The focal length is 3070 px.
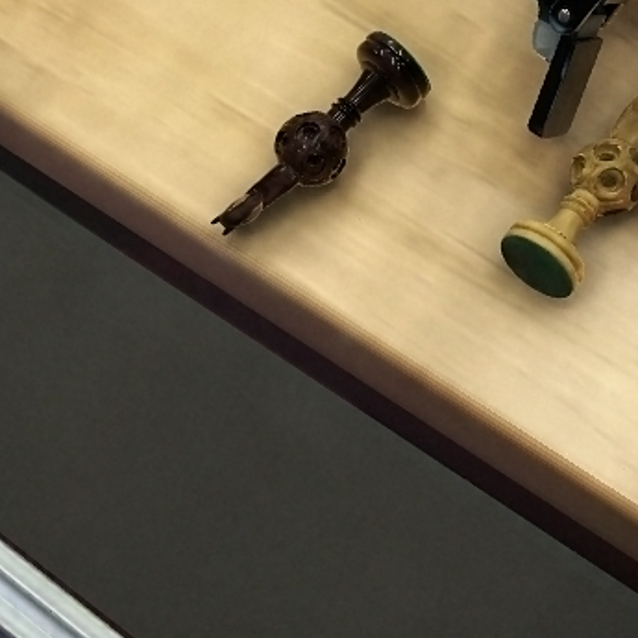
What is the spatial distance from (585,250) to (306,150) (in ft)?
0.338

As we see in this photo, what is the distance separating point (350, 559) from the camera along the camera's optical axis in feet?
6.961

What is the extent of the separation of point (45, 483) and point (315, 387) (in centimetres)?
20.5

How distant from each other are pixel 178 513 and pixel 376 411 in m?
0.997

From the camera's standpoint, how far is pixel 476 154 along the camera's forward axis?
3.582 feet

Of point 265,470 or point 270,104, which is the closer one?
point 270,104

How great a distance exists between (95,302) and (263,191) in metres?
1.185

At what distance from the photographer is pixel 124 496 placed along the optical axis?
2173 mm

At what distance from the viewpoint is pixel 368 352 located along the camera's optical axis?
1.066 m

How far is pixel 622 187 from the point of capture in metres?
1.052

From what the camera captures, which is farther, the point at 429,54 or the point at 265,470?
the point at 265,470

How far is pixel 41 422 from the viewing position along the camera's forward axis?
7.262 feet

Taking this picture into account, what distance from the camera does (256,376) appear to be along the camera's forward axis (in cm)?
220.5

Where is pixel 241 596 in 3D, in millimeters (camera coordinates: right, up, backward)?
(-54, -191, -2121)

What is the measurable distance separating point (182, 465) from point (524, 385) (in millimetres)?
1150

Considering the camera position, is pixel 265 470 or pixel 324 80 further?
pixel 265 470

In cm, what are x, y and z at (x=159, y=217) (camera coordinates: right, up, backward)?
(-5.7, 3.7, -110.7)

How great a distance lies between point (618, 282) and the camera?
105.7cm

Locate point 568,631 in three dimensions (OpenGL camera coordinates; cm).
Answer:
(16.7, -20.9, -207.0)

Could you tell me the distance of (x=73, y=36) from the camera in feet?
3.759

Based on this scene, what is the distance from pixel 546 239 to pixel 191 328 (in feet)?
3.969
